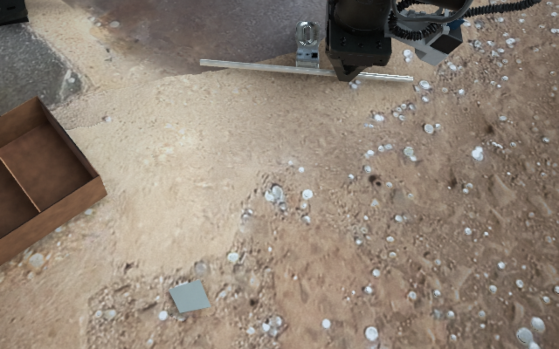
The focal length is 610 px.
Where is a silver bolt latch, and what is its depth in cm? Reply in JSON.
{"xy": [307, 58], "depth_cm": 75.3}
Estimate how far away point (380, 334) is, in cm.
58.9
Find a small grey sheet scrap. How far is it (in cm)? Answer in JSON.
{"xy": [195, 295], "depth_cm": 60.0}
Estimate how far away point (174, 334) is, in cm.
58.0
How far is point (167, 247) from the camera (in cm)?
62.5
